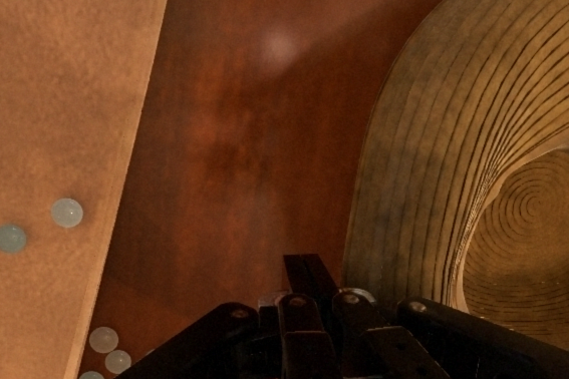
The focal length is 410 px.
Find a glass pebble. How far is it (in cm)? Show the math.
Position in the image: (8, 234)
Edges: (9, 224), (9, 253)
Apparent size = 253 - 224 = 29 px
Physical size: about 1.8 cm
Distance = focal length * physical size / apparent size = 410 * 1.8 / 29 = 25.4 cm
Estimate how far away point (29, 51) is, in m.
0.228
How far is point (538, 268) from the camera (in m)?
0.289
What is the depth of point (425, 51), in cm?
14.7
